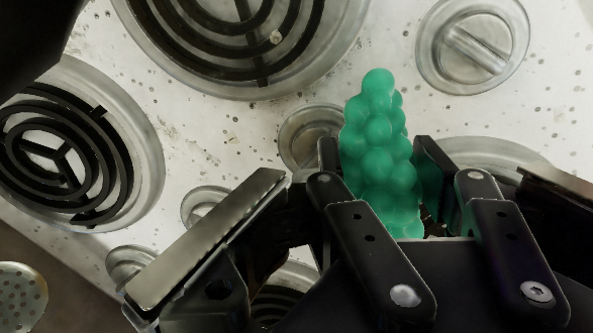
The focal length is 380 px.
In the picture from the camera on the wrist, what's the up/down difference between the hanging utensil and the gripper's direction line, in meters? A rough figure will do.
0.10m down
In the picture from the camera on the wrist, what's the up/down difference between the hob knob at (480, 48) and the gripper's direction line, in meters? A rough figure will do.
0.04m up
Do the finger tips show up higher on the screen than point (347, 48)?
no
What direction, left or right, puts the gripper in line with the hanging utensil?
left
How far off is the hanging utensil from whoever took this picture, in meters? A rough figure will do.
0.23m
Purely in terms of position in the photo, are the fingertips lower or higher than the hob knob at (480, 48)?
lower
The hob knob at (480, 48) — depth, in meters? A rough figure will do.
0.17m
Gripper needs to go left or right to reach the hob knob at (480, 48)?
right
